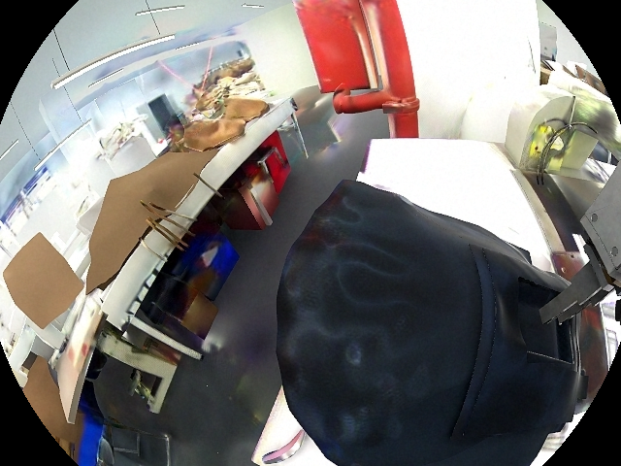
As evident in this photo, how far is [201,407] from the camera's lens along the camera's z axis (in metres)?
1.111

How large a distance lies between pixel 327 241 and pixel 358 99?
90.1 cm

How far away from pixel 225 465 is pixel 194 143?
2307 millimetres

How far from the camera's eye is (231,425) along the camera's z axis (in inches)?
39.30

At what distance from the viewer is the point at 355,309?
0.229 metres

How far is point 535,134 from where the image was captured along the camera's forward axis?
37.6 centimetres

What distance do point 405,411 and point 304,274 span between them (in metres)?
0.201

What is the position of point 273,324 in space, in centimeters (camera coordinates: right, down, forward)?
(-25.8, 63.4, 146.5)

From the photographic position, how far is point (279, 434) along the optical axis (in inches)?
9.94

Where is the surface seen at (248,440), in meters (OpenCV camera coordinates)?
(-0.369, 1.239, 0.917)

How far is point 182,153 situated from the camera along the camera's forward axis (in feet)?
4.862

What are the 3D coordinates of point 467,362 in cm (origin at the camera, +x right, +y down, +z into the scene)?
(16.7, 13.8, 17.3)

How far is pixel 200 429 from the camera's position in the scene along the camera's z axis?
0.987m

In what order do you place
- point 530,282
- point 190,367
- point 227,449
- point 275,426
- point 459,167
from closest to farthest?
point 530,282 < point 275,426 < point 459,167 < point 227,449 < point 190,367

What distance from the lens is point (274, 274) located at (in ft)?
5.830

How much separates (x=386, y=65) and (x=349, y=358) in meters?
1.017

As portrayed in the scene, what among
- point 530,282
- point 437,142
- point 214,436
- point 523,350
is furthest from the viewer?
point 214,436

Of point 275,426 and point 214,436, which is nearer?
point 275,426

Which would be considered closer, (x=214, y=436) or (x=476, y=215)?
(x=476, y=215)

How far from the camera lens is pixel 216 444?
90.6cm

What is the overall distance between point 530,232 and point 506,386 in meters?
0.380

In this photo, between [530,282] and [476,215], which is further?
[476,215]

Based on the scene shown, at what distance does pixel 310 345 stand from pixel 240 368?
139.2 centimetres
